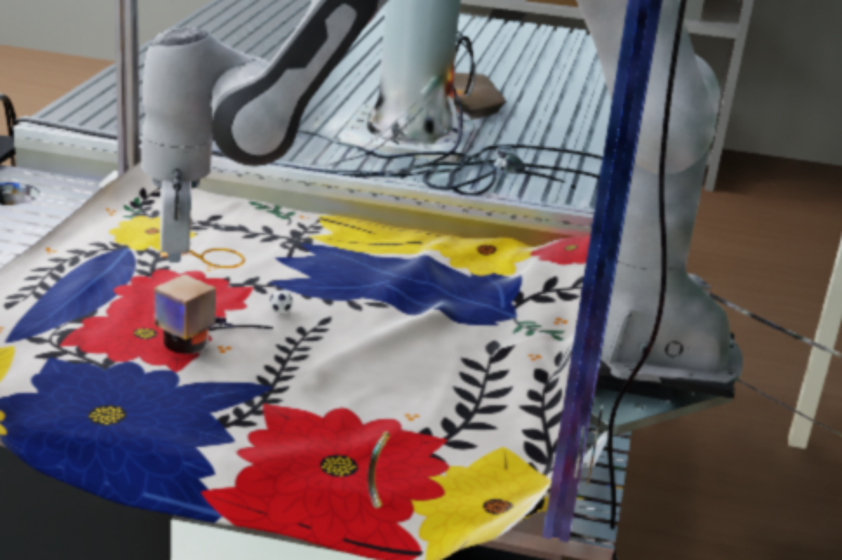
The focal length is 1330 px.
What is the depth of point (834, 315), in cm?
298.8
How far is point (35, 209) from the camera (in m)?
2.220
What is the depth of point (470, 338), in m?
1.910
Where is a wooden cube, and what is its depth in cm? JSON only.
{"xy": [180, 300], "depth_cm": 175.9}
